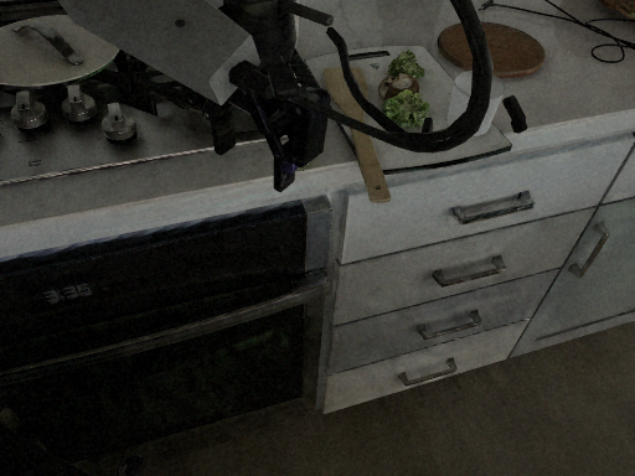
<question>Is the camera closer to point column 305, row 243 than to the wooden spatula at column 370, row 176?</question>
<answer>No.</answer>
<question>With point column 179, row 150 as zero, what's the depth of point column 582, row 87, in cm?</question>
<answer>~16.3 cm.</answer>
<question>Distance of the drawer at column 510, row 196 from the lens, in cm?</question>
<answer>~90.4 cm.</answer>
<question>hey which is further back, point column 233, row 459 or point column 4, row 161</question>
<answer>Point column 233, row 459.</answer>
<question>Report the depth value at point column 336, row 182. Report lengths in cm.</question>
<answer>~72.0 cm.</answer>
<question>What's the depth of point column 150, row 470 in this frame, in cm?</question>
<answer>~132.5 cm.</answer>
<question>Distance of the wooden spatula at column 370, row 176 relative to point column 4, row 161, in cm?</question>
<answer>~45.4 cm.</answer>
